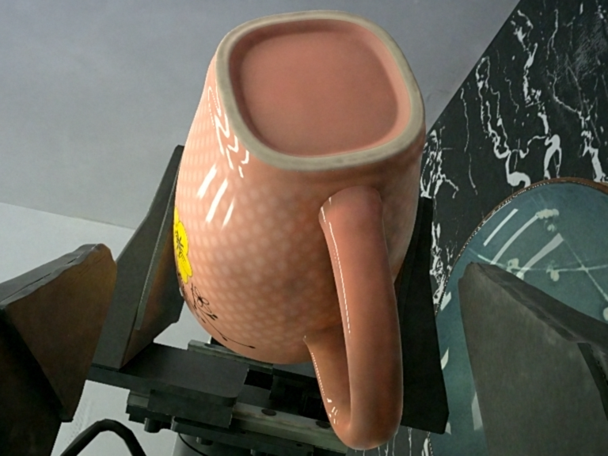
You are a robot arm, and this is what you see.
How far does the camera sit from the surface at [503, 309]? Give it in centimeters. 12.3 centimeters.
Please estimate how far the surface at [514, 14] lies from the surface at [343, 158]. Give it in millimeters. 495 millimeters.
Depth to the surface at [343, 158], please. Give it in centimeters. 13.7 centimeters.
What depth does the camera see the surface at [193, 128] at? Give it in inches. 6.6 inches.
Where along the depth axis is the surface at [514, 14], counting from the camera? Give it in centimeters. 56.0 centimeters.
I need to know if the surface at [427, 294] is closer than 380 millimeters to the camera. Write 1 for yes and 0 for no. 1
